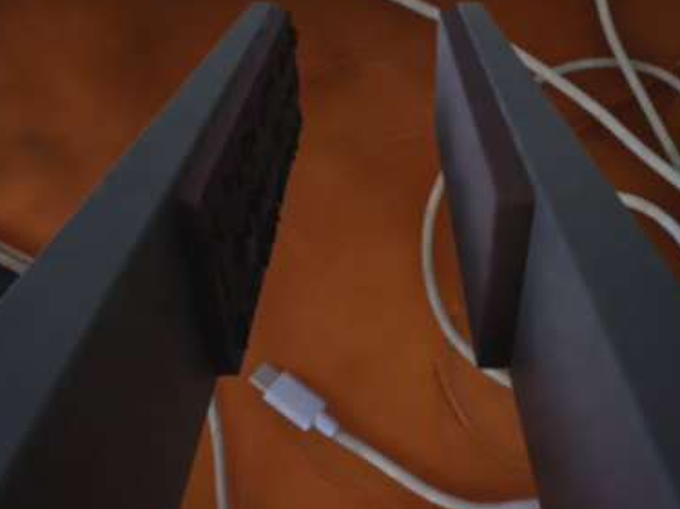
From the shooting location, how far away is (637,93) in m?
0.195

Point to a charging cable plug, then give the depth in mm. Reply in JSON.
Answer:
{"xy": [305, 404], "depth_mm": 194}

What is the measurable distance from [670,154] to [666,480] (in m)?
0.201

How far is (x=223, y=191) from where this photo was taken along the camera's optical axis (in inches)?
2.03

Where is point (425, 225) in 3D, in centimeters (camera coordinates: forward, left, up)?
(20.0, -2.9, 1.0)

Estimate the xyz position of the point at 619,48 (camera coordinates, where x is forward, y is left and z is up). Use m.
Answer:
(0.196, -0.096, 0.071)

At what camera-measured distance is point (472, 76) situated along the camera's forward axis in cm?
6.3

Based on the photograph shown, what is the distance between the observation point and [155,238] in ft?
0.139

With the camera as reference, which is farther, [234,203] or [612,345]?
[234,203]

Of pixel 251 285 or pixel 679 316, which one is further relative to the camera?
pixel 251 285

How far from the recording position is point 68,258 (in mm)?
39

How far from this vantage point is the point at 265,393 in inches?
7.65

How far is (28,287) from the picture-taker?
0.122 feet

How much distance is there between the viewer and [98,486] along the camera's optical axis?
35 mm
